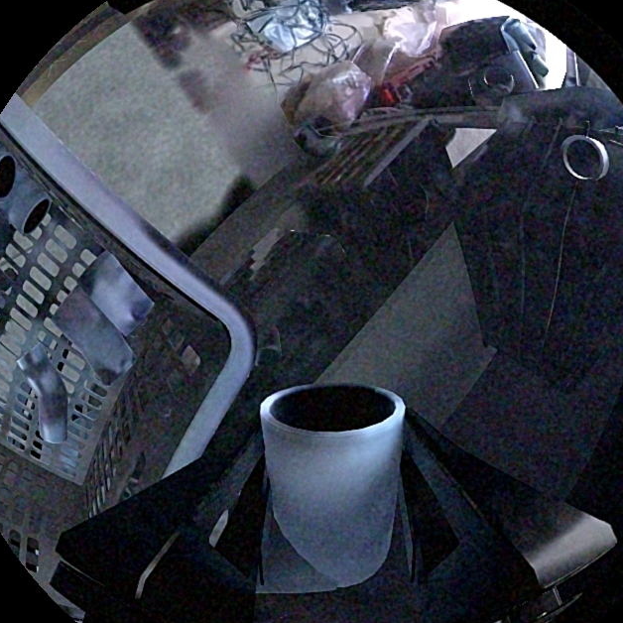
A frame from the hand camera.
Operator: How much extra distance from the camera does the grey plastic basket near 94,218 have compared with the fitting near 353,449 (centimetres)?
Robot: 2.1 cm
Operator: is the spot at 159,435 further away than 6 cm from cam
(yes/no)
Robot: yes
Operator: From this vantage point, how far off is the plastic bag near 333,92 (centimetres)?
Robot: 68.2 cm
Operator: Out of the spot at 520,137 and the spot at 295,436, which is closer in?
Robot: the spot at 295,436
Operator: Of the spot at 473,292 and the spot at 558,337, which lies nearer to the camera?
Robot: the spot at 558,337
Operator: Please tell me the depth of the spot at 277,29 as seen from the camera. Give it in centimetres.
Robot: 56.2 cm
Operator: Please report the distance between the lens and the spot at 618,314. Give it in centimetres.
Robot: 12.9 cm
